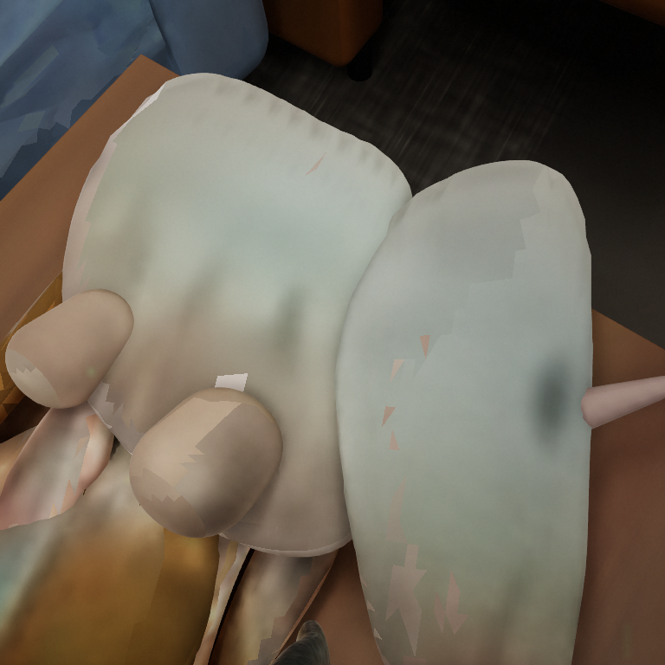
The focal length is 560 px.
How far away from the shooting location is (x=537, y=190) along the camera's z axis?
0.691 feet

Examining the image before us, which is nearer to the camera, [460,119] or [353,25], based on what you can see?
[353,25]

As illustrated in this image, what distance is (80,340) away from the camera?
0.590ft

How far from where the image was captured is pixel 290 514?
171 millimetres

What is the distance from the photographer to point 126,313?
192 millimetres

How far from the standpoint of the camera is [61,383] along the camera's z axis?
0.578 ft

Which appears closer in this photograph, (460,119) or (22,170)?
(22,170)

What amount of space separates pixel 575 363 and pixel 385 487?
2.83 inches

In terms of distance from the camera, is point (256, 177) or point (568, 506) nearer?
point (568, 506)

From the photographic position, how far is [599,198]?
2.529 ft

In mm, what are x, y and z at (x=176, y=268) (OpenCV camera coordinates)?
(-56, -23, 199)

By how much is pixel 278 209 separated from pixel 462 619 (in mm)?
147

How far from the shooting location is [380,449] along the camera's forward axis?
167 millimetres

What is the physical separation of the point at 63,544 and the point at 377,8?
0.803 metres

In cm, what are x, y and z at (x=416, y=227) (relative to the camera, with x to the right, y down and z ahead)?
(3.1, -3.9, 20.5)

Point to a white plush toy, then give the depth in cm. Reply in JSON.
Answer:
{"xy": [217, 295], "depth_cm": 19.5}

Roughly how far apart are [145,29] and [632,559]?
609mm

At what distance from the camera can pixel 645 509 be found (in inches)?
7.96
